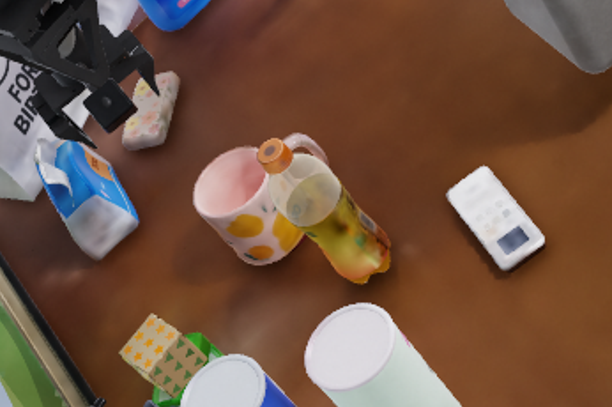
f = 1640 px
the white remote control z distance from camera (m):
1.63
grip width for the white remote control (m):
0.05
